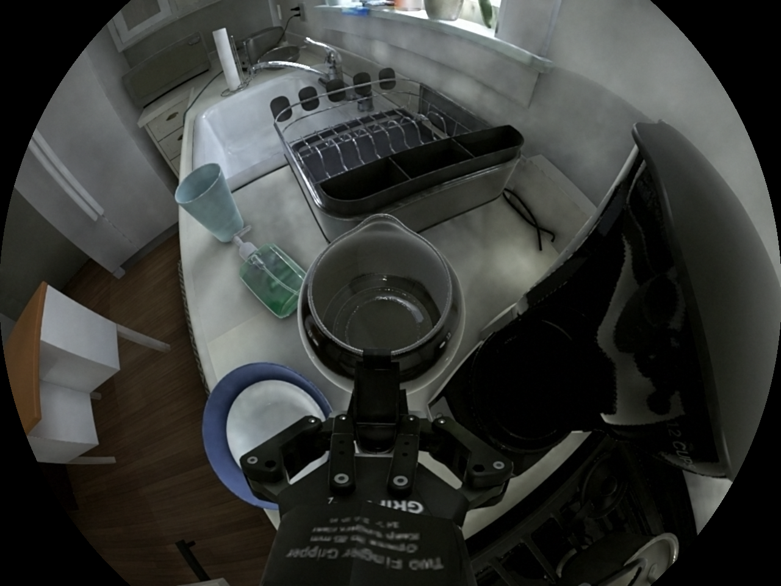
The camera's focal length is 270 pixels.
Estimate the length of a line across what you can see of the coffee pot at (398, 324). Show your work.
Actual size ≈ 12.3 cm
Edge pixels: (301, 287), (439, 374)
Apparent size = √((439 − 301)² + (374 − 287)²) = 163 px
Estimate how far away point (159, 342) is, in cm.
113.7
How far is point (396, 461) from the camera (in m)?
0.108
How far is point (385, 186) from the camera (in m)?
0.319
